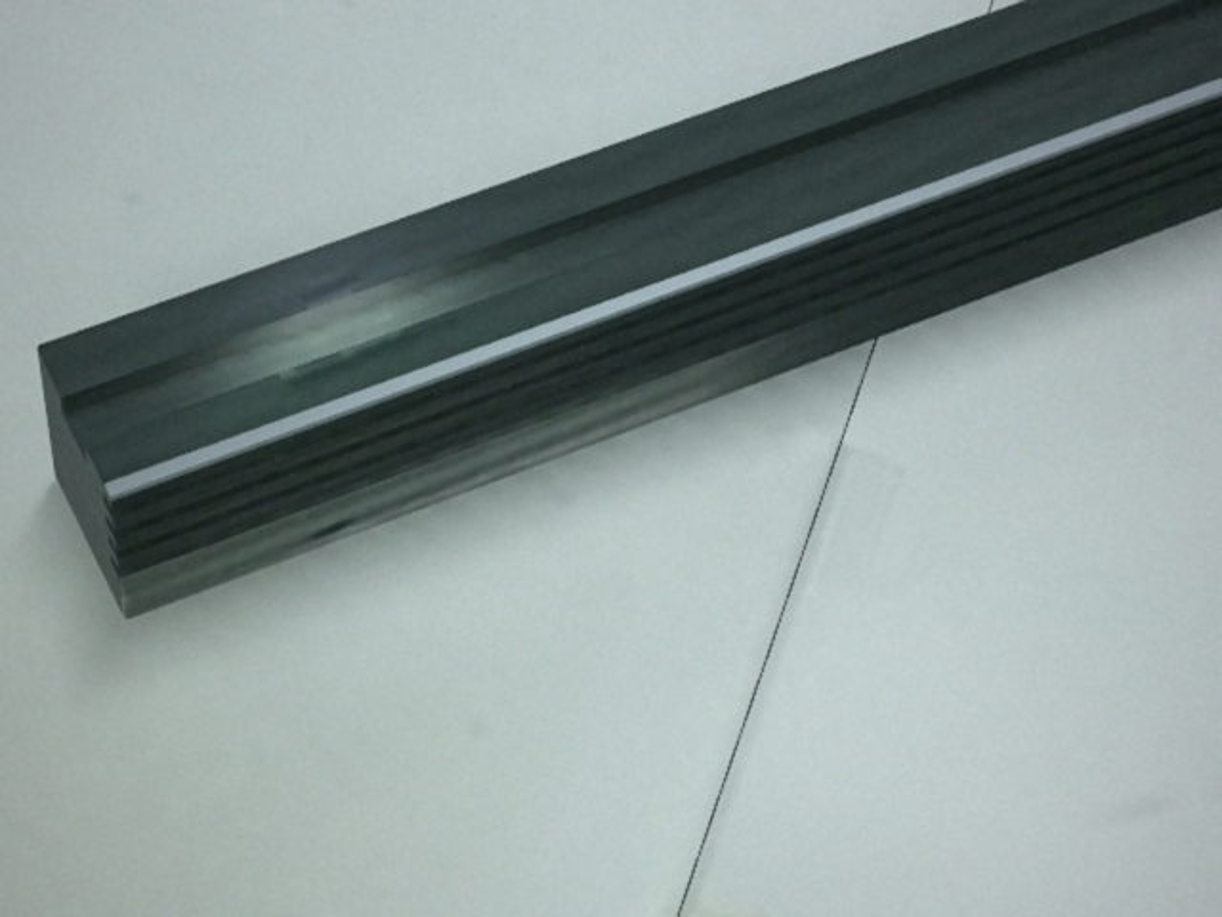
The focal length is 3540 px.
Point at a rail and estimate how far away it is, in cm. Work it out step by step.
Location: (1024, 153)
Opposite edges: (606, 147), (697, 404)
Apparent size = sqrt((697 - 606)^2 + (404 - 147)^2) = 273 px
Real size: about 6.0 cm
Depth = focal length * real size / apparent size = 3540 * 6.0 / 273 = 77.8 cm
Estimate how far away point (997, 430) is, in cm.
76.7
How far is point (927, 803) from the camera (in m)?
0.713
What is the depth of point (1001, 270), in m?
0.781
